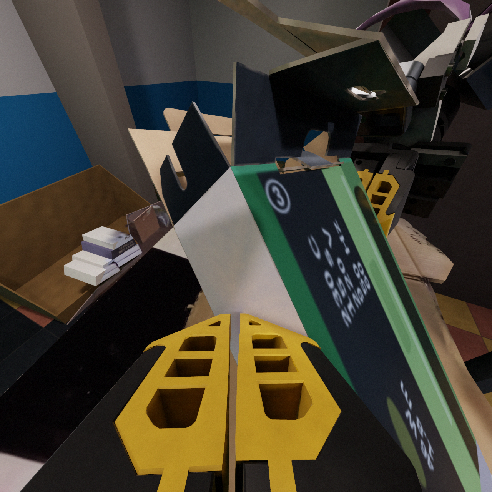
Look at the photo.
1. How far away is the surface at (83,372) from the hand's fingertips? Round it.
32cm
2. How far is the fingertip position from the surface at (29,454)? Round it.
33cm
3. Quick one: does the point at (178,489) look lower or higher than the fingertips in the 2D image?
Lower
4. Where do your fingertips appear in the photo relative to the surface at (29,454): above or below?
Above
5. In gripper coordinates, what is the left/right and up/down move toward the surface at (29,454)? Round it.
Left 24cm, down 23cm
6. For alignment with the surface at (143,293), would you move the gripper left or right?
Left
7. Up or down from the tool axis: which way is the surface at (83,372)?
Down
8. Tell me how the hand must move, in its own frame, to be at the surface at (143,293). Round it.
Left 18cm, down 16cm, forward 24cm
